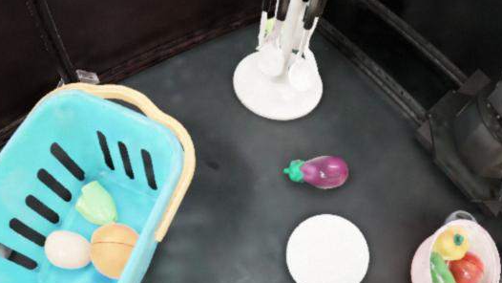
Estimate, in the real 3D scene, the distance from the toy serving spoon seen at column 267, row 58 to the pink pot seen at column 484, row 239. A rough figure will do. My estimate is 0.37 m.
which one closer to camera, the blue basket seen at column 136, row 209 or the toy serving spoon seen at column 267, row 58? The blue basket, by the look of it.
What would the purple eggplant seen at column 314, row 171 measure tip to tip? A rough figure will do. around 0.08 m
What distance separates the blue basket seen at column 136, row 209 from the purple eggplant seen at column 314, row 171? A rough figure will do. Around 0.22 m, point to point.
